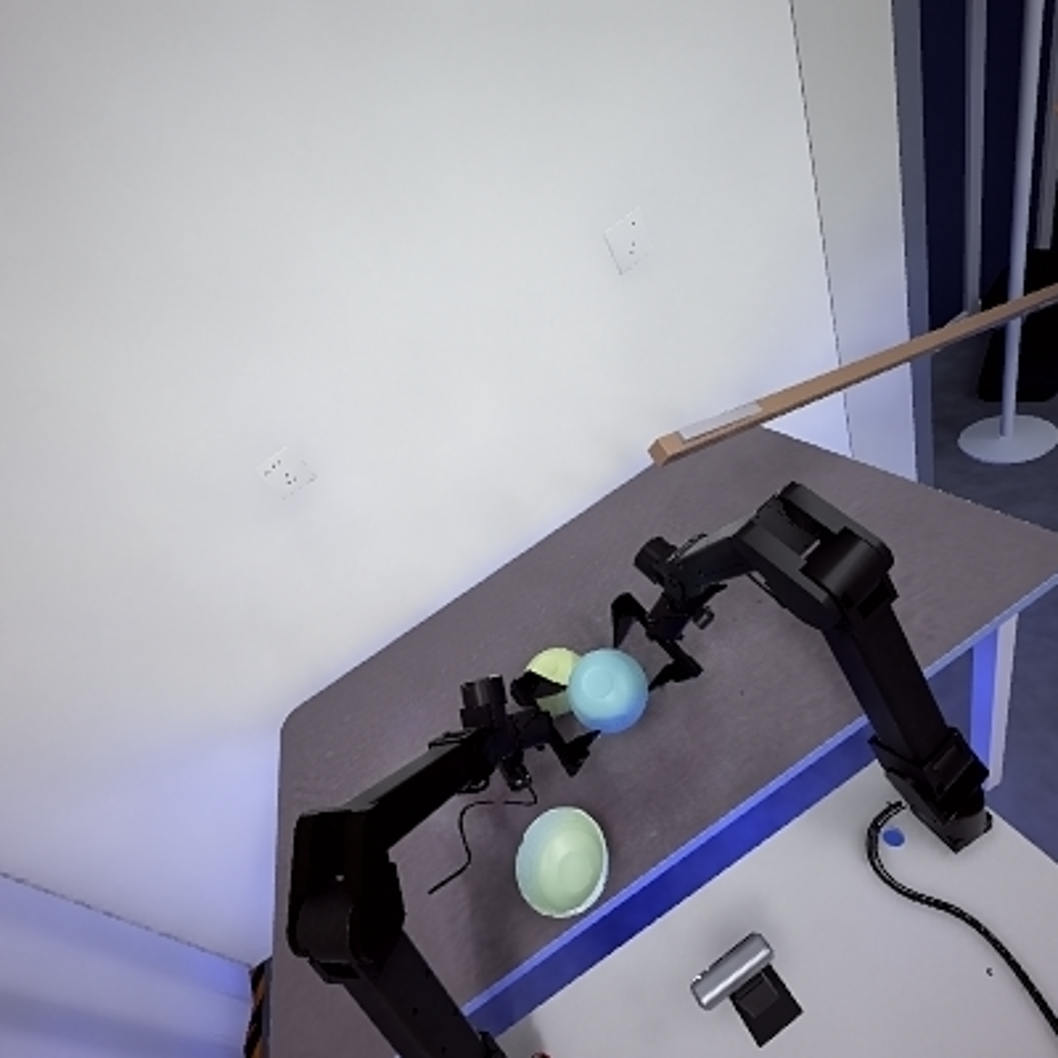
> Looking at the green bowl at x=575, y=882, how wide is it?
129 mm.
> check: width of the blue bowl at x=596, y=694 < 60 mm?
Nope.
